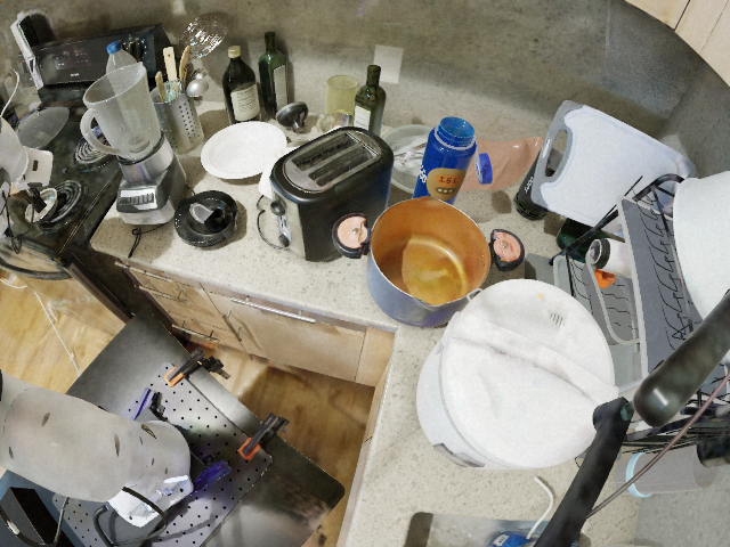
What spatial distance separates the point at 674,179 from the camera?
1.542ft

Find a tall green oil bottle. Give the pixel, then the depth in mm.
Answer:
(276, 83), 880 mm

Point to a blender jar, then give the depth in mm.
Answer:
(120,117), 552 mm

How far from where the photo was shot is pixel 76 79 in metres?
0.813

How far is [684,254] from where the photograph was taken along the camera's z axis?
410 millimetres

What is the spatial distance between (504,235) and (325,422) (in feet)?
3.431

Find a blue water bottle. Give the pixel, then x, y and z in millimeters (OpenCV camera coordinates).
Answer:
(453, 132), at (172, -274, 654)

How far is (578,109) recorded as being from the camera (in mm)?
574

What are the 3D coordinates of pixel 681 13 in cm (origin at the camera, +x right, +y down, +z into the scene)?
(51.1, -42.1, 31.2)

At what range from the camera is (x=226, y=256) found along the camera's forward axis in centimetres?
74.4

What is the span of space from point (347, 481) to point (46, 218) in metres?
1.321

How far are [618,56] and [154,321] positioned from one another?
1263 mm

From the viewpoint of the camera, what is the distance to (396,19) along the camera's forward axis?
2.349 feet

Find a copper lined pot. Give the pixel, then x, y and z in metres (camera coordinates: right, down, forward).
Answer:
(411, 269), at (0.097, -0.008, 0.758)

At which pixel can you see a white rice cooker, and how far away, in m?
(513,340), 0.412 m

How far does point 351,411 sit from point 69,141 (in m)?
1.442

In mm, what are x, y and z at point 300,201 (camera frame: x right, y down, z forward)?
(-109, -122, 596)

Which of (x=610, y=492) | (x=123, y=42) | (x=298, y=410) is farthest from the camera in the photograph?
(x=298, y=410)

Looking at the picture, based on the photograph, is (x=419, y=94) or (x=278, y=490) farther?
(x=419, y=94)

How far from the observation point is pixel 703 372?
0.474ft

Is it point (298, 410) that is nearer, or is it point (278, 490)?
point (278, 490)

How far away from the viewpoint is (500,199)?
892 mm
